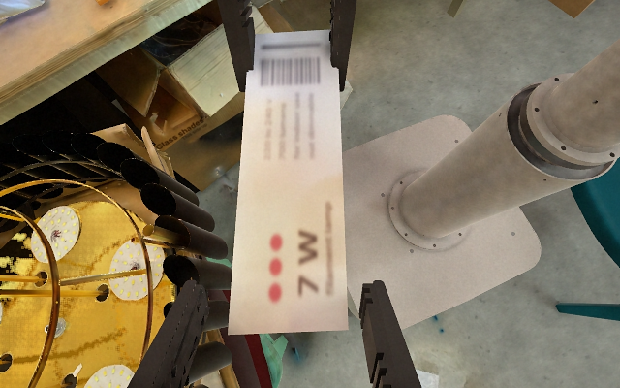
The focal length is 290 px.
Depth reading at the surface at (441, 377)? Answer: 104.4 centimeters.
Distance of the surface at (403, 160) from the lens? Answer: 94.5 centimeters.
Depth of the white small product box at (278, 165) from the viewer? Answer: 11.1 centimeters.
Is the camera closer to the surface at (150, 122) than to the surface at (365, 27)? Return a boolean. Answer: True
Estimate the distance from the camera to the surface at (218, 160). Answer: 114.6 centimeters.
Depth estimate for the surface at (469, 340), please. Answer: 107.7 centimeters.
